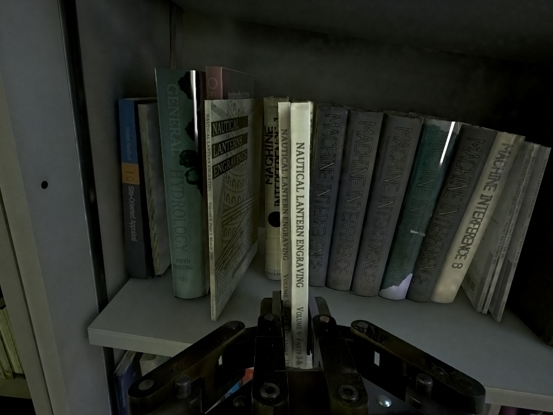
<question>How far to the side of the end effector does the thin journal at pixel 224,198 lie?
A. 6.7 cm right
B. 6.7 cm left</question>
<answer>B. 6.7 cm left</answer>
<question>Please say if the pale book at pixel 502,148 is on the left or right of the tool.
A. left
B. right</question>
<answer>B. right</answer>
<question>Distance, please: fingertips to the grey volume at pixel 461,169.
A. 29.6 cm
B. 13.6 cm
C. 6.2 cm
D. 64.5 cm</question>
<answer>A. 29.6 cm</answer>
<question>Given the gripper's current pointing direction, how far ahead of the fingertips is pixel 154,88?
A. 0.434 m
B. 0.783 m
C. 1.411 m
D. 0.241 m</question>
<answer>D. 0.241 m</answer>
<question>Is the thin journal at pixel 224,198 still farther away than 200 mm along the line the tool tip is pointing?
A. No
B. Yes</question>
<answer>A. No</answer>
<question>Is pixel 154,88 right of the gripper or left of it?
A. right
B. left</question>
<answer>B. left</answer>
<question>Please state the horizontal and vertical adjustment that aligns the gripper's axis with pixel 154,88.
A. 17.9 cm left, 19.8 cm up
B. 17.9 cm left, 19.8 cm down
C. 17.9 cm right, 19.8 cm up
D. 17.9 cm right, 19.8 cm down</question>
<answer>A. 17.9 cm left, 19.8 cm up</answer>
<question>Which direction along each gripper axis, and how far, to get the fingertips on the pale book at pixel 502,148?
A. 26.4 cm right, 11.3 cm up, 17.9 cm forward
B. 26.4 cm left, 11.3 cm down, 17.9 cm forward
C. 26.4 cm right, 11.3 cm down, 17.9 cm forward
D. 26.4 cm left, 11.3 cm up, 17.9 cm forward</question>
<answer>A. 26.4 cm right, 11.3 cm up, 17.9 cm forward</answer>
